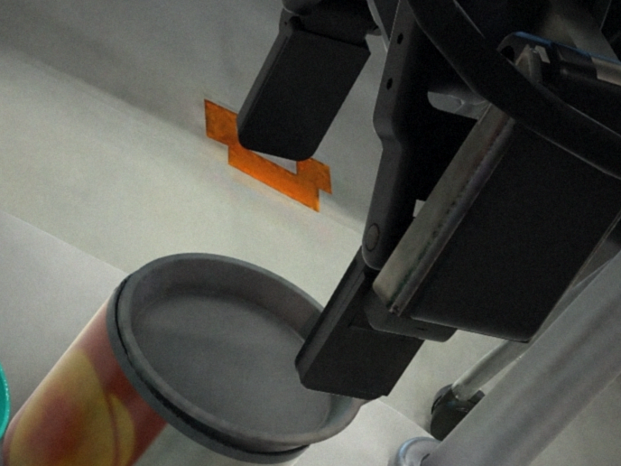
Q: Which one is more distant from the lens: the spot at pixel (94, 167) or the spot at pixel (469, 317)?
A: the spot at pixel (94, 167)
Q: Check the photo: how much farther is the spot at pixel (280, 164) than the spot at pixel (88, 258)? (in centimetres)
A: 109.4 cm
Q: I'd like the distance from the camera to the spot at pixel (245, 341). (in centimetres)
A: 40.1 cm
